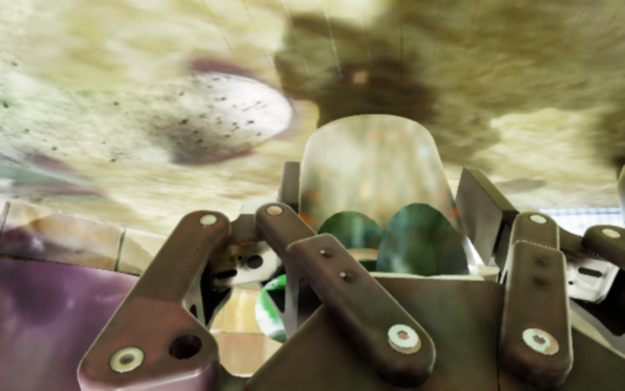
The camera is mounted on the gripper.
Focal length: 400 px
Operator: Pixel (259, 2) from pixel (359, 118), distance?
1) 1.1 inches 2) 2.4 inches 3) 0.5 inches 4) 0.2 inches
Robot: 2
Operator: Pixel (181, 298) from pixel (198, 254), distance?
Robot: 0.6 inches
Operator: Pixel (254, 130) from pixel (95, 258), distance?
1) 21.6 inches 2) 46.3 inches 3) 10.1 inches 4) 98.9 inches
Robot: 3
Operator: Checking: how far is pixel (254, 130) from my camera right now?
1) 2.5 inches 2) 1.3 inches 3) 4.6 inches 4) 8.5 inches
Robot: 4
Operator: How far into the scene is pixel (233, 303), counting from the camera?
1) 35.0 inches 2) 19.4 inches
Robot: 2
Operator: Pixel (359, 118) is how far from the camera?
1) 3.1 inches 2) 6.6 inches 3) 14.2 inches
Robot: 2
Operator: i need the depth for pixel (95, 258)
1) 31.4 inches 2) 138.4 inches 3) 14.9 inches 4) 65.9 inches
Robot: 3
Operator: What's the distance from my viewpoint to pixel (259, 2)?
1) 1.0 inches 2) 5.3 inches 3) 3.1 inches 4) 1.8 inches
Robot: 2
